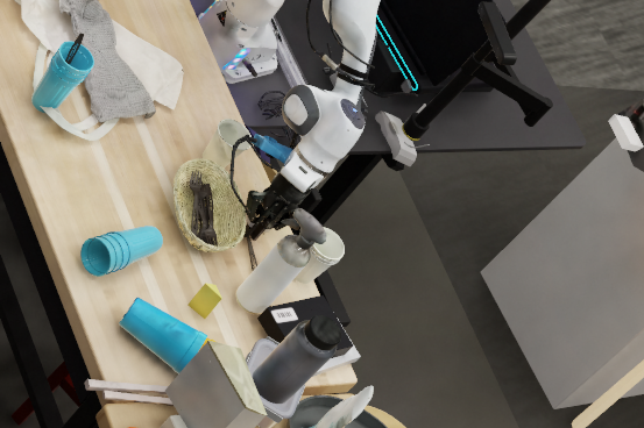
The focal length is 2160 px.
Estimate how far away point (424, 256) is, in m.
6.271
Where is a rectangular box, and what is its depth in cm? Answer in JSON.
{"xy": [210, 391], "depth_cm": 391.7}
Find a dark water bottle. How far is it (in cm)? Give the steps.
Position in the image: (296, 349)
Edge pixels: (274, 348), (308, 380)
Size in pixels = √((308 − 274)² + (380 − 348)²) = 47 px
Actual size ≈ 8.7 cm
Distance from the camera = focal length × actual size ÷ size in pixels = 2160 × 8.7 ÷ 47 = 399.8 cm
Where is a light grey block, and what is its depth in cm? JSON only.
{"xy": [174, 426], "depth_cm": 397.1}
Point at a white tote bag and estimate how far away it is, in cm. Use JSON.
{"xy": [146, 61], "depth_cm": 455.3}
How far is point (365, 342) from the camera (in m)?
5.917
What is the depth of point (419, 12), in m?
5.089
